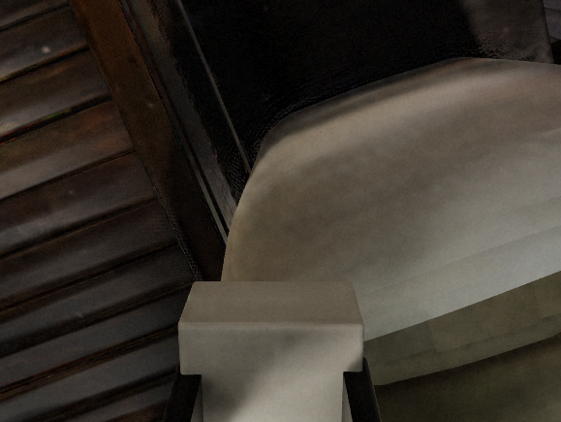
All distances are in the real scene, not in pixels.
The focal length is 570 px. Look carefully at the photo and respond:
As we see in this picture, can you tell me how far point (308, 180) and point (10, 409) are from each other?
344 mm

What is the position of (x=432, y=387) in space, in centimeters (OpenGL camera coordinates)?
(13.0, -15.0, -48.8)

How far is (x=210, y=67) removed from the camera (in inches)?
25.47

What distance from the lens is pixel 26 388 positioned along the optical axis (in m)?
0.46

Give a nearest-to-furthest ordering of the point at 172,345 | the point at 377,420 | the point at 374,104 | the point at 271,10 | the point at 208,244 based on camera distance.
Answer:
1. the point at 377,420
2. the point at 374,104
3. the point at 208,244
4. the point at 172,345
5. the point at 271,10

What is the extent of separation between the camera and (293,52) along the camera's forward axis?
0.56m

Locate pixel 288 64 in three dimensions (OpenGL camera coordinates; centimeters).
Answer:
(0.8, 14.5, -56.7)

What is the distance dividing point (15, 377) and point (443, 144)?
0.39 metres

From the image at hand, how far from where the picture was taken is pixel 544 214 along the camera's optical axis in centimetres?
20.6

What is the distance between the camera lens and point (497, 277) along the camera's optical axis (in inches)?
8.13

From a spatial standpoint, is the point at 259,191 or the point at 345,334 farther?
the point at 259,191

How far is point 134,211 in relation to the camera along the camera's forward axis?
1.400 ft

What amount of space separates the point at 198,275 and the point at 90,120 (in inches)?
5.37

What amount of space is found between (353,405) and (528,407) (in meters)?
0.36

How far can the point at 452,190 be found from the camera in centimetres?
22.0

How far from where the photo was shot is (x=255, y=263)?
23.7 centimetres

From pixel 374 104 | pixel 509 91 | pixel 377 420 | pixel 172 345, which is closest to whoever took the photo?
pixel 377 420

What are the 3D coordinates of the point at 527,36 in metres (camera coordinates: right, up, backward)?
(0.243, 0.172, -0.561)

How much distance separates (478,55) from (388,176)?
15.10 inches

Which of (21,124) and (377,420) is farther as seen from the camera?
(21,124)

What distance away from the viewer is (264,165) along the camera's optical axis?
36.4 centimetres

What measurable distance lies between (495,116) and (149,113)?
0.777ft

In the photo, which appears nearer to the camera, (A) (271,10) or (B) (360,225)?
(B) (360,225)
